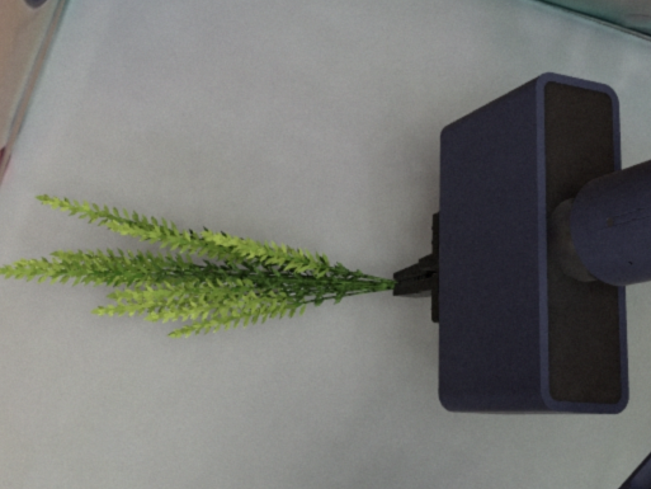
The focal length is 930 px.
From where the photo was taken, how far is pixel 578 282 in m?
0.405

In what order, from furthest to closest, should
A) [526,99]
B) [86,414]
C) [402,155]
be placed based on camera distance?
[402,155], [86,414], [526,99]

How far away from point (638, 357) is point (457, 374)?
22.3 cm

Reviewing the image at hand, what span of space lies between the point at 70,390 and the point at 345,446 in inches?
6.96

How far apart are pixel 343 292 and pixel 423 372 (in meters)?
0.095

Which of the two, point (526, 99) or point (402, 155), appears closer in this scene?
point (526, 99)

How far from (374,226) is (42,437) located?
248 millimetres

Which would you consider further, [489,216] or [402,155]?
[402,155]

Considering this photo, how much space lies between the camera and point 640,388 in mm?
615

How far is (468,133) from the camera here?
0.461 metres

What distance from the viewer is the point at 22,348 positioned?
0.576m

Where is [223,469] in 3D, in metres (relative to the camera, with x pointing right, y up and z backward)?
(-0.064, -0.141, -0.582)

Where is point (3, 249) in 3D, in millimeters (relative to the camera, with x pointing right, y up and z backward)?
(-203, -3, -581)

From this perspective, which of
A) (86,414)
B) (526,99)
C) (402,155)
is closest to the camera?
(526,99)

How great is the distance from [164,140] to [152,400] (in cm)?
16.7

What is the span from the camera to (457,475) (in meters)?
0.596

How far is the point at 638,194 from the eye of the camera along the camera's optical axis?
34.7 cm

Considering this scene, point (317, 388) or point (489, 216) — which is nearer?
point (489, 216)

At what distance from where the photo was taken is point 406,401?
0.598 metres

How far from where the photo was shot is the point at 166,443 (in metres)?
0.580

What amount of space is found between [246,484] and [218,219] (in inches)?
6.64

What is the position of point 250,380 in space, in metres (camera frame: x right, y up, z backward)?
(-0.048, -0.086, -0.589)

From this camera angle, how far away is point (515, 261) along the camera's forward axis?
1.356 feet
